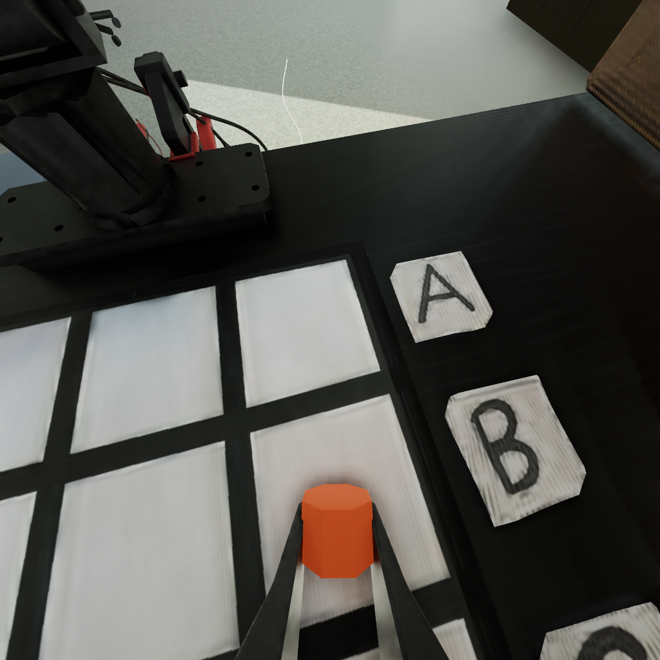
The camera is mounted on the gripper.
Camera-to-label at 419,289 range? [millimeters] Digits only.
153
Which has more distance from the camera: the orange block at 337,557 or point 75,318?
point 75,318
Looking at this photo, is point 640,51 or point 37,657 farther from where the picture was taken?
point 640,51
